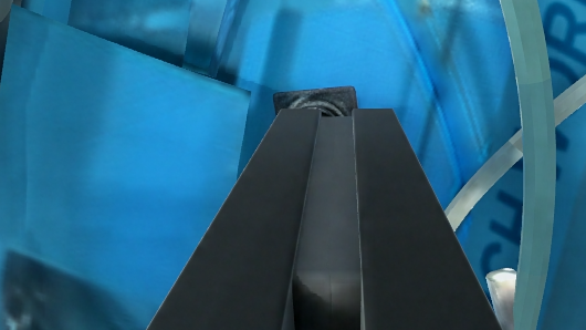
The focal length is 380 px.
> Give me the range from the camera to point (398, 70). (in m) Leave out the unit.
0.077
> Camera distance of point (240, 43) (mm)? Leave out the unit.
81
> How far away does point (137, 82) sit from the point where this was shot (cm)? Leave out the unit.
7.1
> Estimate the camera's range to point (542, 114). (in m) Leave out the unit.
0.057
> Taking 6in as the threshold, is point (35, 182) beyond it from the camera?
No
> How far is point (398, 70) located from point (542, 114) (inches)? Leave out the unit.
1.2
